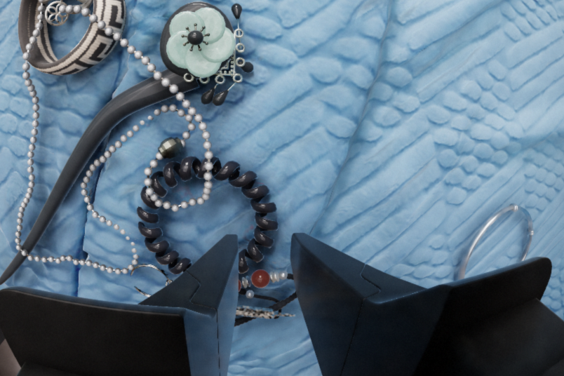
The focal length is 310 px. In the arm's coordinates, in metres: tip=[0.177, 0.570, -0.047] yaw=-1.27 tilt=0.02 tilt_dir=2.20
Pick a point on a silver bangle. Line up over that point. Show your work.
Silver bangle: at (481, 233)
Spot straight below the gripper: (260, 221)
Gap right in the picture ≈ 0.119 m
Gap up in the picture ≈ -0.014 m
Picture right, in the arm's axes = (cos(yaw), sin(yaw)) = (cos(-1.27), sin(-1.27)) = (0.296, -0.955)
Picture up, in the arm's axes = (-sin(yaw), cos(yaw)) = (0.955, 0.296)
Move = gap right × picture right + gap up × picture up = 0.119 × (0.296, -0.955) + (-0.014) × (0.955, 0.296) = (0.022, -0.118) m
Target = tip + move = (0.177, 0.570) + (0.022, -0.118) = (0.199, 0.452) m
Distance to move = √(0.022² + (-0.118)²) = 0.120 m
Lined up to begin with (within 0.02 m)? 0.120 ≥ 0.02, so no
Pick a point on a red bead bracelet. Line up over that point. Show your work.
Red bead bracelet: at (262, 278)
Spot straight below the gripper: (260, 221)
Gap right in the picture ≈ 0.001 m
Gap up in the picture ≈ -0.021 m
Picture right, in the arm's axes = (cos(yaw), sin(yaw)) = (cos(-1.27), sin(-1.27)) = (0.296, -0.955)
Picture up, in the arm's axes = (-sin(yaw), cos(yaw)) = (0.955, 0.296)
Move = gap right × picture right + gap up × picture up = 0.001 × (0.296, -0.955) + (-0.021) × (0.955, 0.296) = (-0.020, -0.007) m
Target = tip + move = (0.177, 0.570) + (-0.020, -0.007) = (0.157, 0.563) m
Distance to move = √((-0.020)² + (-0.007)²) = 0.021 m
Lined up to begin with (within 0.02 m)? 0.021 ≥ 0.02, so no
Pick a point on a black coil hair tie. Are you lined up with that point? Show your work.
Black coil hair tie: at (222, 175)
Spot straight below the gripper: (260, 221)
Gap right in the picture ≈ -0.015 m
Gap up in the picture ≈ 0.022 m
Picture right, in the arm's axes = (cos(yaw), sin(yaw)) = (cos(-1.27), sin(-1.27)) = (0.296, -0.955)
Picture up, in the arm's axes = (-sin(yaw), cos(yaw)) = (0.955, 0.296)
Move = gap right × picture right + gap up × picture up = -0.015 × (0.296, -0.955) + 0.022 × (0.955, 0.296) = (0.017, 0.021) m
Target = tip + move = (0.177, 0.570) + (0.017, 0.021) = (0.194, 0.591) m
Distance to move = √(0.017² + 0.021²) = 0.027 m
Lined up (within 0.02 m)? 0.027 ≥ 0.02, so no
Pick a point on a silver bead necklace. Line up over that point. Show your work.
Silver bead necklace: at (174, 145)
Spot straight below the gripper: (260, 221)
Gap right in the picture ≈ -0.033 m
Gap up in the picture ≈ 0.033 m
Picture right, in the arm's axes = (cos(yaw), sin(yaw)) = (cos(-1.27), sin(-1.27)) = (0.296, -0.955)
Picture up, in the arm's axes = (-sin(yaw), cos(yaw)) = (0.955, 0.296)
Move = gap right × picture right + gap up × picture up = -0.033 × (0.296, -0.955) + 0.033 × (0.955, 0.296) = (0.022, 0.041) m
Target = tip + move = (0.177, 0.570) + (0.022, 0.041) = (0.199, 0.611) m
Distance to move = √(0.022² + 0.041²) = 0.047 m
Lined up to begin with (within 0.02 m)? 0.047 ≥ 0.02, so no
